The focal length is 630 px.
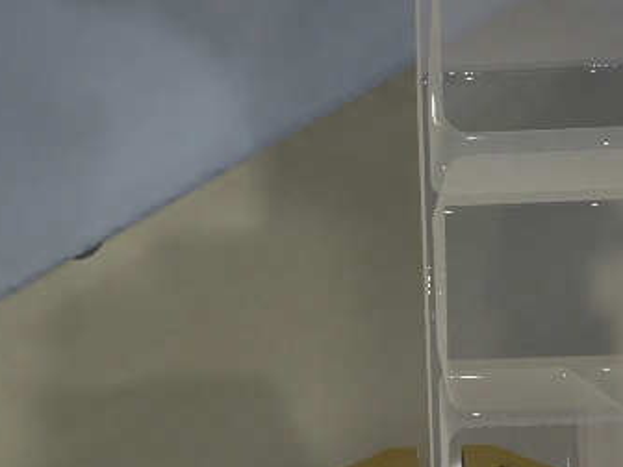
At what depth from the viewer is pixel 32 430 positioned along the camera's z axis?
0.162 metres

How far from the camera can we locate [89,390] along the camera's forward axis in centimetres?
16.1

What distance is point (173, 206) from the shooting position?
0.160 meters

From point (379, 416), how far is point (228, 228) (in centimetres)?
5.8

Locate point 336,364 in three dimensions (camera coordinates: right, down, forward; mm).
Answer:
(6, 32, 152)

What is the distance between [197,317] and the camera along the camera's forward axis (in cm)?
15.8

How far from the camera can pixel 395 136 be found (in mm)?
153

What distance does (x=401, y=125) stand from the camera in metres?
0.153

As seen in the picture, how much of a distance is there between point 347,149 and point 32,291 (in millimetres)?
84

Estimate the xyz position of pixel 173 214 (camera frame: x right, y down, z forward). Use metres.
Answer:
(-0.033, -0.004, 0.160)

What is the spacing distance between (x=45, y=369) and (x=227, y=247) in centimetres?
5.3

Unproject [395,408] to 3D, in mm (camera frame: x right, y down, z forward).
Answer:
(20, 42, 149)

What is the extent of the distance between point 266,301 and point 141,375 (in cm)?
3.5

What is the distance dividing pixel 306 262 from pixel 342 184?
0.81 inches

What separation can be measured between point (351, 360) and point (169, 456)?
5.0 cm

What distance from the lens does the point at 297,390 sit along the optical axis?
0.153 metres

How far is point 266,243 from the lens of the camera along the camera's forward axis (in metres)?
0.156

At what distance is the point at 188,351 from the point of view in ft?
0.518
